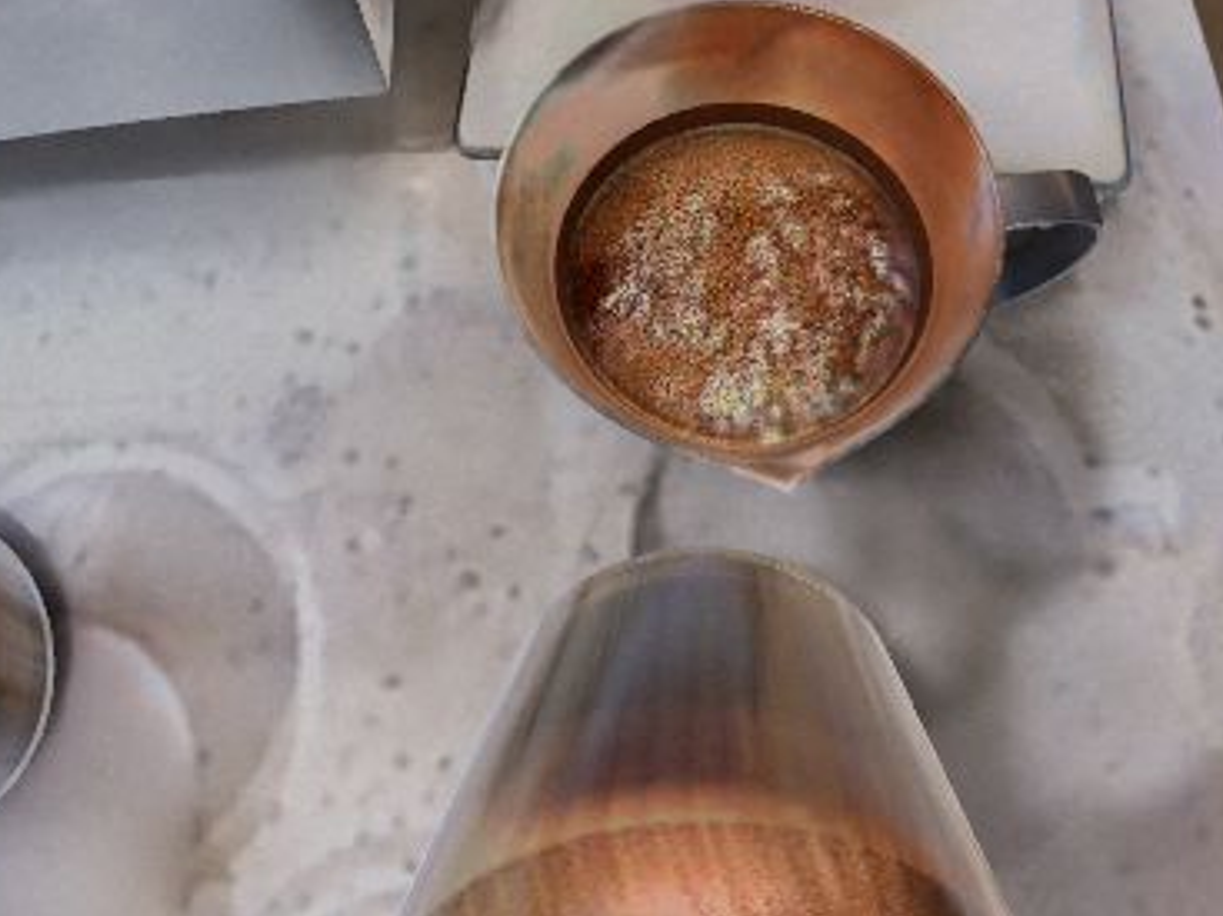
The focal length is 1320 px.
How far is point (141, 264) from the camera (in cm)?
24.1
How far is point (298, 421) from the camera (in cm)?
23.0
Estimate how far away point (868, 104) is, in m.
0.205
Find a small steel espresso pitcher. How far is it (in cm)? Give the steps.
Location: (708, 228)
Endpoints: (542, 86), (952, 370)
Apparent size = sqrt((952 - 542)**2 + (370 - 86)**2) = 499 px
Real size ~ 7.4 cm
Depth = focal length * real size / apparent size = 1320 * 7.4 / 499 = 19.6 cm
